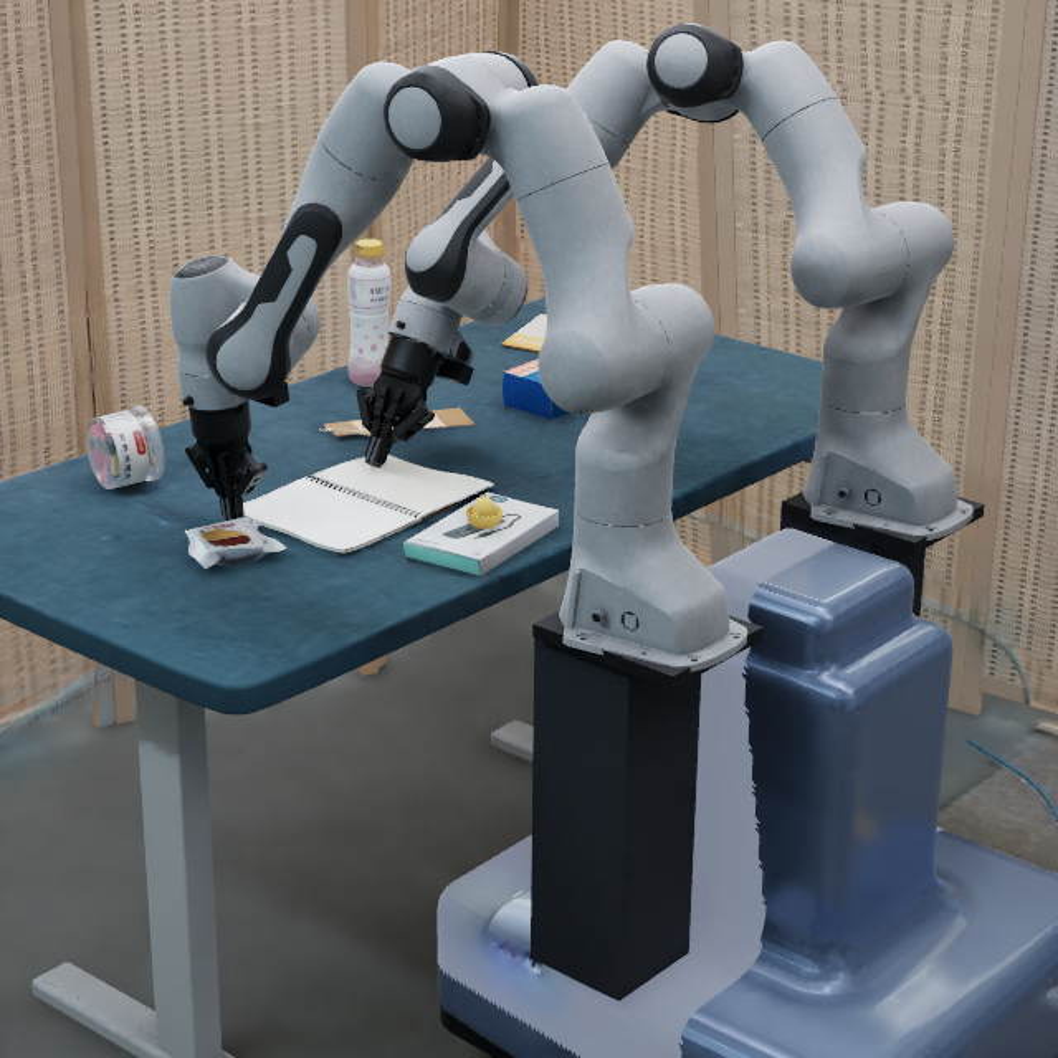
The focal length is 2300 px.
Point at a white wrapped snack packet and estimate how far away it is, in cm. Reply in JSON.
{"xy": [248, 539], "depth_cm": 284.9}
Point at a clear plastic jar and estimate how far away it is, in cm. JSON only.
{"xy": [128, 442], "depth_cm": 301.1}
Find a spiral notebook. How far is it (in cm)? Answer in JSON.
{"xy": [397, 491], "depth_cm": 303.1}
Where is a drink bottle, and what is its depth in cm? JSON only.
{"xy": [369, 293], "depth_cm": 337.5}
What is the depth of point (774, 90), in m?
2.88
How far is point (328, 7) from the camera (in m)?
3.76
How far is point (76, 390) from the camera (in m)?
3.80
